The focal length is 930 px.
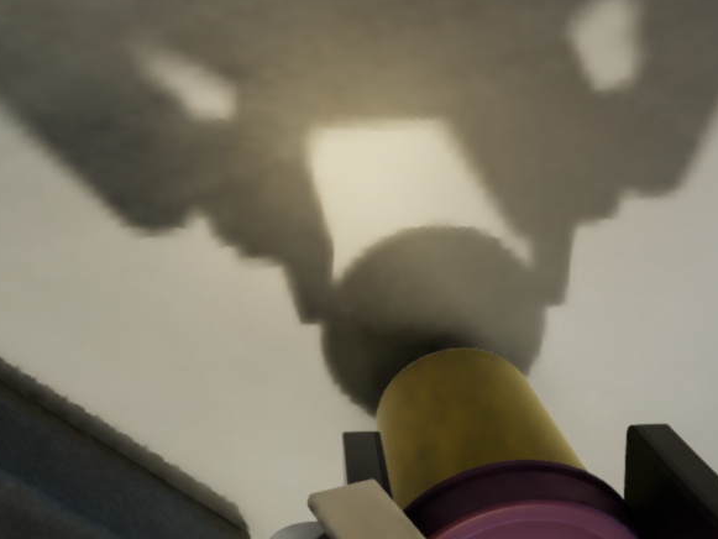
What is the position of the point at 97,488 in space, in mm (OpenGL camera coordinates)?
(-56, -47, -197)

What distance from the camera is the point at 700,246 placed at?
0.674 ft

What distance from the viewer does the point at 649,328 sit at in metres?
0.214

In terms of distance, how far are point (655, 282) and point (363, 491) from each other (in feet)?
0.373

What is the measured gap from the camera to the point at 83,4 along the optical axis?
16.7cm

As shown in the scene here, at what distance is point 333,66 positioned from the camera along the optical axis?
17.7 centimetres

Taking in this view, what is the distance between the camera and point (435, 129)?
186 millimetres

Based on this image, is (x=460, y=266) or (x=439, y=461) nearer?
(x=439, y=461)

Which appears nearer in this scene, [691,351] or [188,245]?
[188,245]

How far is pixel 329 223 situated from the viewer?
0.633ft

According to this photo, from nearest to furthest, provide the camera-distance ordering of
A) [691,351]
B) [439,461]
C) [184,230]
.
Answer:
[439,461], [184,230], [691,351]

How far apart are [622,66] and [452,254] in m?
0.051

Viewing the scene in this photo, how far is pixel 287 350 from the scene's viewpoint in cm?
20.6

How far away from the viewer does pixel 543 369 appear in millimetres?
216

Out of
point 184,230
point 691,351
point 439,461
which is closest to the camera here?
point 439,461

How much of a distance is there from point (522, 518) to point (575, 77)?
8.6 cm

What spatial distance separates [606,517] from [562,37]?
0.292 feet

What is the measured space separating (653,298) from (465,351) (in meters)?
0.045

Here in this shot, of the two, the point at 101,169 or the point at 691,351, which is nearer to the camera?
the point at 101,169

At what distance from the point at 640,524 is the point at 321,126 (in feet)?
0.306

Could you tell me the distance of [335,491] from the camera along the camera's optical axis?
0.119m

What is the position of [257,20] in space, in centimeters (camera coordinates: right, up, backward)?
(-1.9, 4.7, -17.2)

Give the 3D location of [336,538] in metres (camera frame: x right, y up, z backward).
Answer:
(-0.003, -0.031, -0.109)
